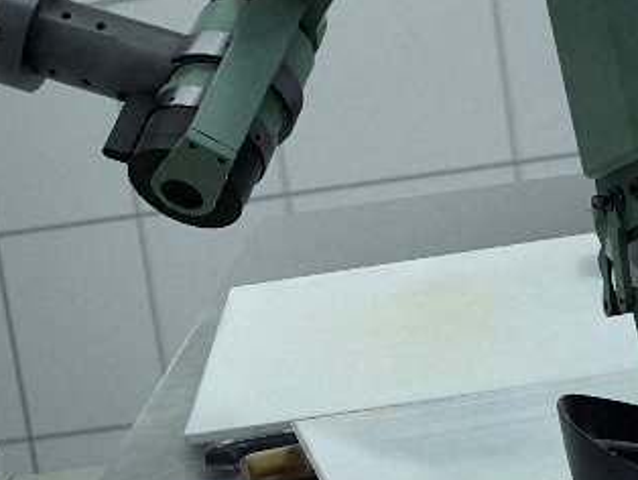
- The spot at (454, 212): more than 1.1 m from the lens or not?
- yes
- The spot at (189, 446): more than 3 m from the lens or not?
- no
- The spot at (502, 220): more than 3 m from the lens or not?
- no
- The spot at (433, 440): more than 0.63 m from the lens or not?
- yes
- The spot at (370, 263): more than 1.2 m from the lens or not?
- yes
- The spot at (427, 212): more than 1 m from the lens or not?
- yes
